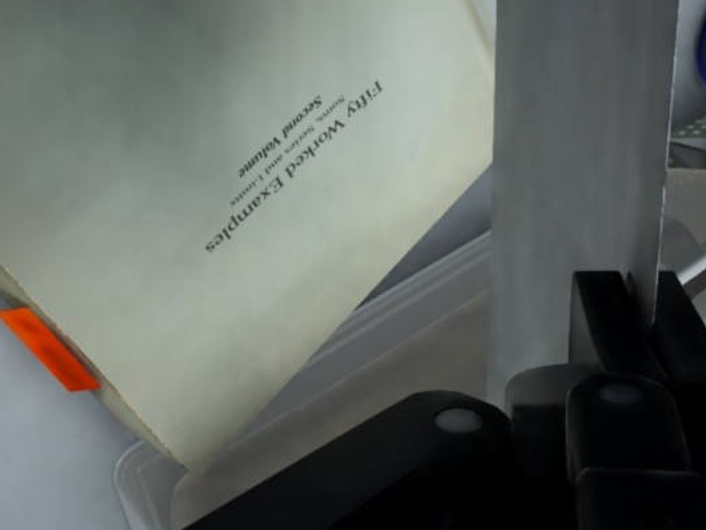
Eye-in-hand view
### What's the camera depth reading for pixel (192, 190) (millimeters)? Write numbers in words.
three hundred fifty-one millimetres

### Judging by depth only, is pixel (523, 10) nearer to the viewer than pixel (298, 310)? (yes/no)
yes

### I need to know: is pixel (107, 374) nearer the camera than pixel (675, 413) is? (yes/no)
no

### Looking at this photo, what's the depth of pixel (46, 286) (millimeters)? Write numbers in words.
three hundred twenty-eight millimetres

